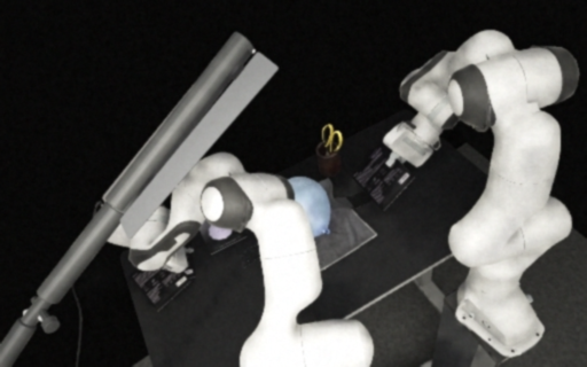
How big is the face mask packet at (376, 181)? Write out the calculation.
Real size ~ 14.0 cm
Opposite edges: (365, 193), (398, 160)
Size in pixels = sqrt((398 - 365)**2 + (193 - 160)**2) = 47 px
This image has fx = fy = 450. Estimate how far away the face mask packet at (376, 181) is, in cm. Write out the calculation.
Depth = focal length * real size / size in pixels = 450 * 14.0 / 47 = 134.0 cm
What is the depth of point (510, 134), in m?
0.767
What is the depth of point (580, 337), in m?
1.891
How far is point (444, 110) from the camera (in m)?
1.160
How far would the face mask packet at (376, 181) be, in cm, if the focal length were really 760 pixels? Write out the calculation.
Depth = focal length * real size / size in pixels = 760 * 14.0 / 47 = 226.4 cm
